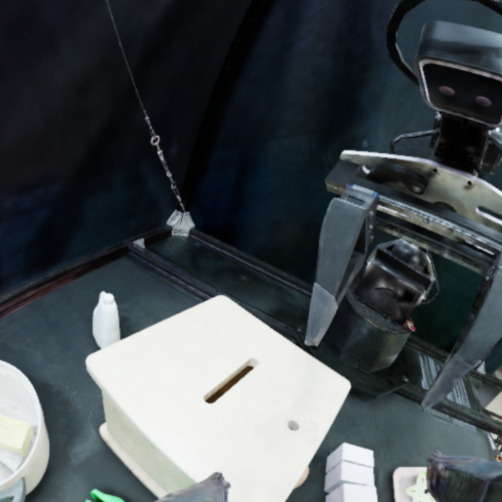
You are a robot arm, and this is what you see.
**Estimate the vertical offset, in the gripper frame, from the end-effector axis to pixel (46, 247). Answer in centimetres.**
Up 8.8 centimetres.

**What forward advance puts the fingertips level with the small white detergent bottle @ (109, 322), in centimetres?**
20.0 centimetres.

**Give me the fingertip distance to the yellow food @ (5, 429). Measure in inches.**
9.3 inches.

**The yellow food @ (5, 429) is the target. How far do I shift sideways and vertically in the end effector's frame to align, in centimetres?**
Left 22.4 centimetres and down 5.7 centimetres.

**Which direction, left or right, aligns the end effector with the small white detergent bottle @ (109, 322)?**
Left.

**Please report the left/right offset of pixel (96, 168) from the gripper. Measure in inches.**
Left 10.7 inches.

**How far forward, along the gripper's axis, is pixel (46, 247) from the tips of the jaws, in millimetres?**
240 millimetres.

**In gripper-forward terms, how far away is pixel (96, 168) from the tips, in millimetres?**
275 millimetres.

